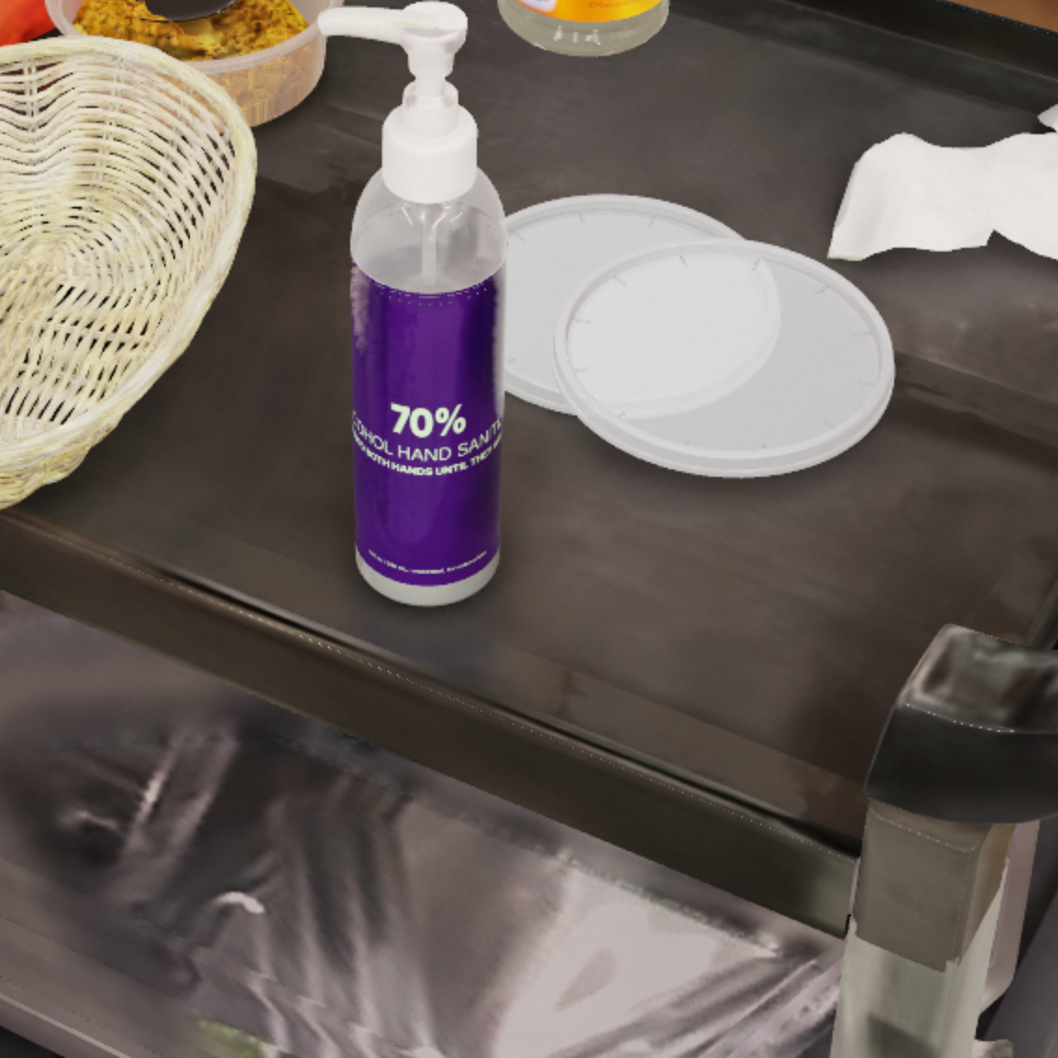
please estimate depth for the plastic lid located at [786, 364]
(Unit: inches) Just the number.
40.6

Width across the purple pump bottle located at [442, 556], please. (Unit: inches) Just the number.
1.8

